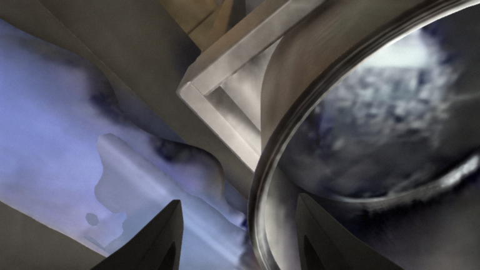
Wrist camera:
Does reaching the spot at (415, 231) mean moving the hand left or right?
right

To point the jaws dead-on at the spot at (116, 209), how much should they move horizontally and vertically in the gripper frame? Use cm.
8.0 centimeters to the left, 5.7 centimeters down

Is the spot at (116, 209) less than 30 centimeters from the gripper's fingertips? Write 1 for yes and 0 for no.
1

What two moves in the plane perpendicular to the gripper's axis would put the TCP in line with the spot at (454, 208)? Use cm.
13.4 centimeters to the right, 5.1 centimeters down

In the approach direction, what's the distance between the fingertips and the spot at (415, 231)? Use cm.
4.7 centimeters

